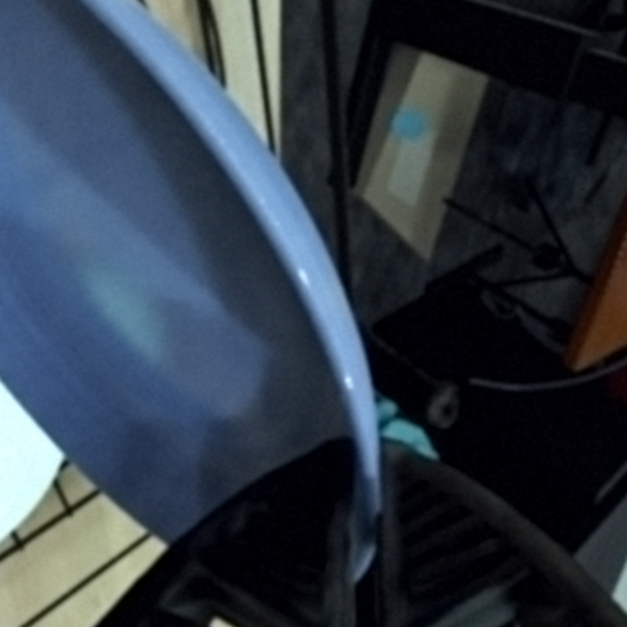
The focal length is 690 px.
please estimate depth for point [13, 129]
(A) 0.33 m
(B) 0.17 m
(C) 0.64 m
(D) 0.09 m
B
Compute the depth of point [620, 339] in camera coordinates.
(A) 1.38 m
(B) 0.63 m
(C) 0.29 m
A
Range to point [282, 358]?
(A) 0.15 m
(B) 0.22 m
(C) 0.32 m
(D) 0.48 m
A
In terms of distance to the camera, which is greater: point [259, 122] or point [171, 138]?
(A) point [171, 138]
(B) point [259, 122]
B
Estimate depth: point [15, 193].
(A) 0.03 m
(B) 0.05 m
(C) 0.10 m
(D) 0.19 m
D
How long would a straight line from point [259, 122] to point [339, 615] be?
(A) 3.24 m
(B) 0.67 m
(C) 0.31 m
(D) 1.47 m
C
